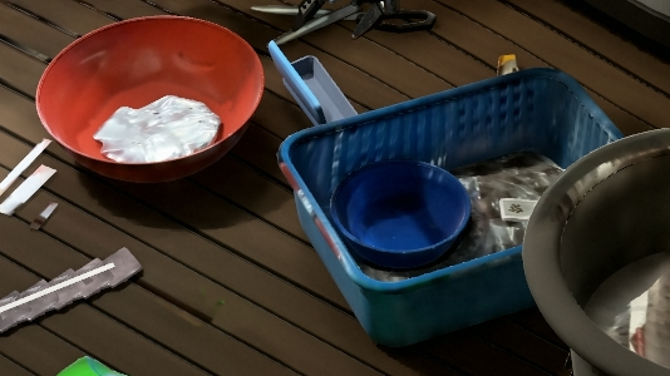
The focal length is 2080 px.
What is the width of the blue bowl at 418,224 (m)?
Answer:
0.17m
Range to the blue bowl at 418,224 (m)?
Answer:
2.57m
